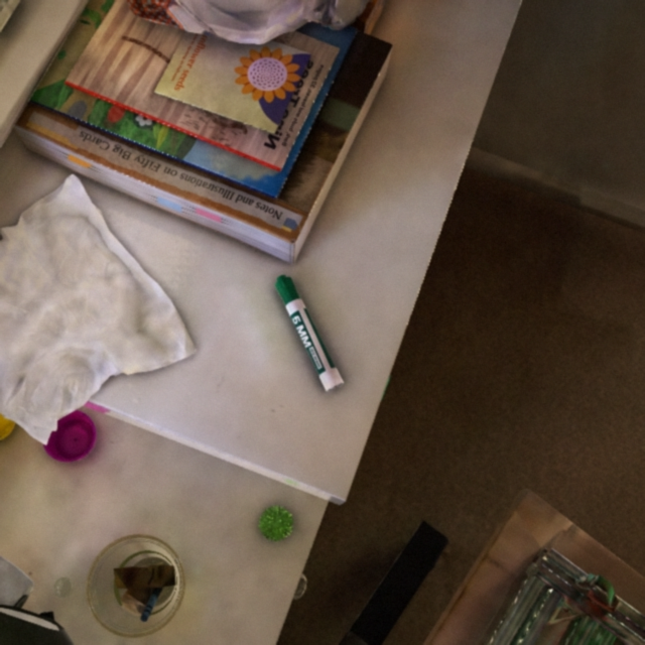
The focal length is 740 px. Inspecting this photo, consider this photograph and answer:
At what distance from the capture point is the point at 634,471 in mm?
1800

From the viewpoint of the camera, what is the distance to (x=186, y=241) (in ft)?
2.422

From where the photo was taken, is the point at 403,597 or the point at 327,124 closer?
the point at 327,124

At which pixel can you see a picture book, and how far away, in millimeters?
[90, 20], 738 millimeters

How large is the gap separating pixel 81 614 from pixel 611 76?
55.60 inches

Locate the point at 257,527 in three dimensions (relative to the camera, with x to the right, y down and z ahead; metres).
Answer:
(-0.076, 0.239, 0.865)

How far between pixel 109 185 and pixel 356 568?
1205 mm

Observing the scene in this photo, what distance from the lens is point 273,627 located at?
83.4cm

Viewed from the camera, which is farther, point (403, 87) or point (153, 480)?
point (153, 480)

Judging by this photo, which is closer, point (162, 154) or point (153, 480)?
point (162, 154)

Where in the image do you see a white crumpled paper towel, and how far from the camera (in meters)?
[50, 366], 0.675 meters

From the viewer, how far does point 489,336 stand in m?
1.877

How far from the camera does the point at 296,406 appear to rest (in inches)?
27.44

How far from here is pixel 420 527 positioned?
1.640 metres

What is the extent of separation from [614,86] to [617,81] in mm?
17

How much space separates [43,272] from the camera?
710mm

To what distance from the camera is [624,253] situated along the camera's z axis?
1.975 m

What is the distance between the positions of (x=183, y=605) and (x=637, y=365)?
4.699ft

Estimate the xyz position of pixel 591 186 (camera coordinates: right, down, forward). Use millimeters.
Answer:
(695, -351, 1923)
